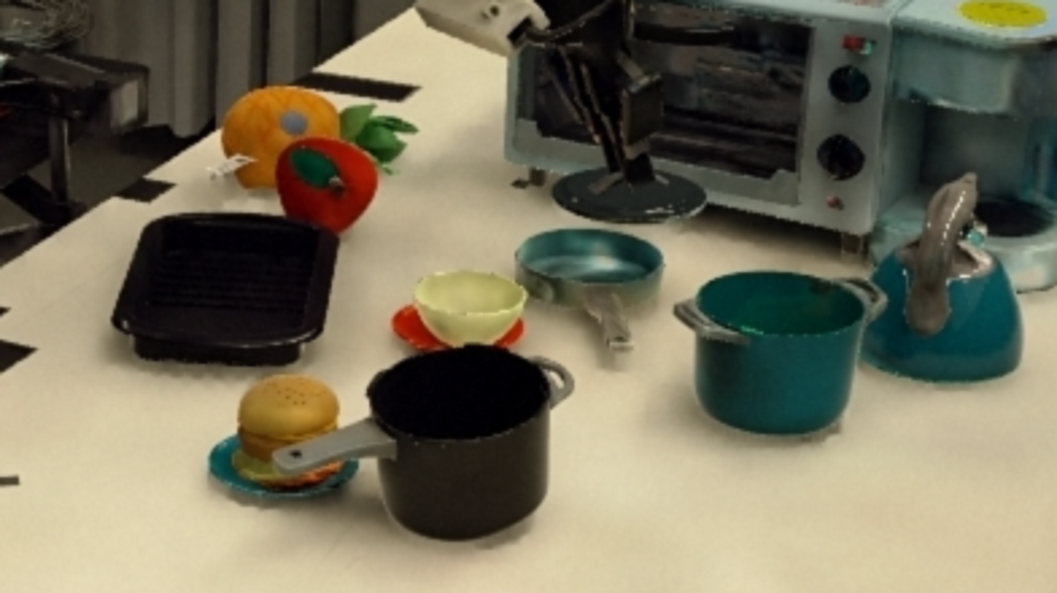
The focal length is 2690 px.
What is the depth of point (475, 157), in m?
2.324
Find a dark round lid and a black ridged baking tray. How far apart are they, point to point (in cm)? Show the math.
Dark round lid: pixel (605, 203), depth ≈ 195.0 cm
Black ridged baking tray: pixel (211, 308), depth ≈ 202.7 cm
Gap in the image plane ≈ 29.4 cm
Depth gap = 202.7 - 195.0 = 7.7 cm
Distance = √(gap in the image plane² + depth gap²) = √(29.4² + 7.7²) = 30.4 cm
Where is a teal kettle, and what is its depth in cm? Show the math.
Position in the image: (931, 340)
Edge pixels: (941, 189), (941, 382)
Apparent size = 382 - 189 = 193 px
True size ≈ 13.6 cm
Depth = focal length × true size / apparent size = 2690 × 13.6 / 193 = 189.6 cm
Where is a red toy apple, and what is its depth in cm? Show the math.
Position in the image: (335, 171)
Edge pixels: (276, 164), (374, 199)
Apparent size = √((374 - 276)² + (199 - 164)²) = 104 px
True size ≈ 8.3 cm
Depth = focal length × true size / apparent size = 2690 × 8.3 / 104 = 214.7 cm
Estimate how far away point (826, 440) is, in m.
1.831
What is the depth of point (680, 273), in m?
2.093
